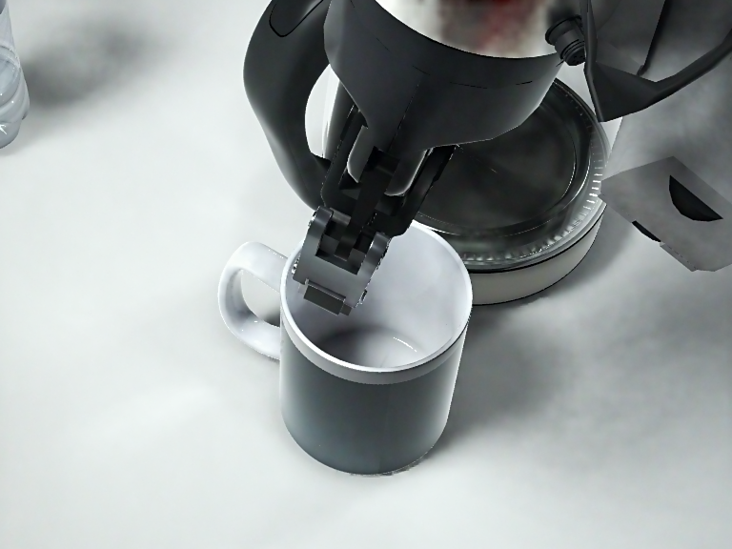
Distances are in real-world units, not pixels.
Question: Tell me the distance between the spot at [387, 32] and the spot at [721, 9].
Answer: 9.8 cm

Question: Of the spot at [379, 115] and the spot at [539, 14], which one is farther from the camera?
Answer: The spot at [379, 115]

Question: Of the two, the spot at [387, 32] and the spot at [279, 158], which one is farther back?
Answer: The spot at [279, 158]

